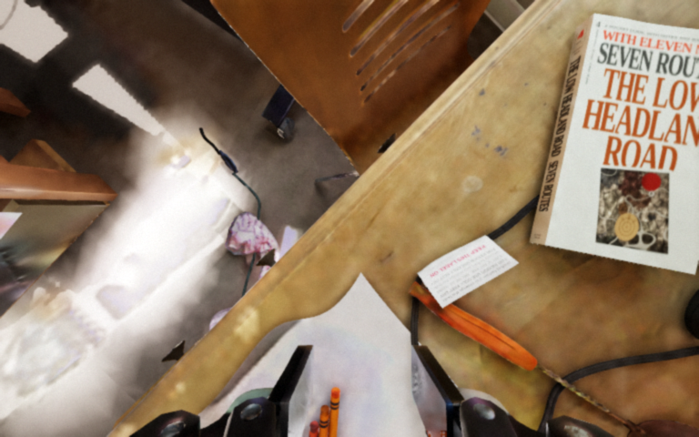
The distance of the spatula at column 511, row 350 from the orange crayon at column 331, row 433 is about 165mm.
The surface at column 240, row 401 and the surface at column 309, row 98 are 329mm apart.
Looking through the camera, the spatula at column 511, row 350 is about 188mm away.
